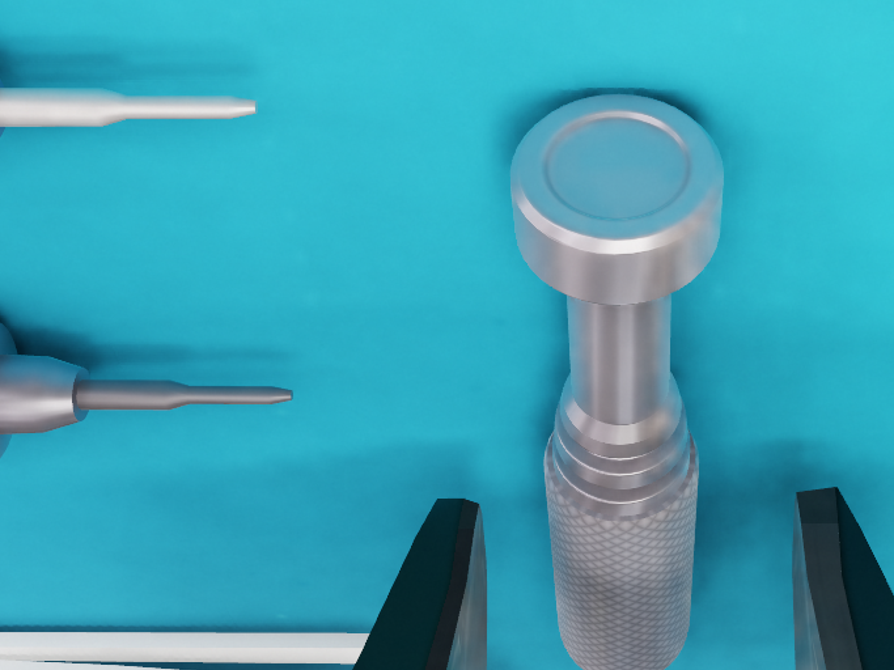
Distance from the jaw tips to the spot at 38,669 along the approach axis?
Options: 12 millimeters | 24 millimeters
24 millimeters
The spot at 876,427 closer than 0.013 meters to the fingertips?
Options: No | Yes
No
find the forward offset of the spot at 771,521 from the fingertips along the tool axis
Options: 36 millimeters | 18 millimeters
18 millimeters
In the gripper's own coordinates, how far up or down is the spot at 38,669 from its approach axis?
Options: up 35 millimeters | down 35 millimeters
down 35 millimeters
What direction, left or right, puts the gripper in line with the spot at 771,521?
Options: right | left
right
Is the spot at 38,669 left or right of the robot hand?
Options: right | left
left
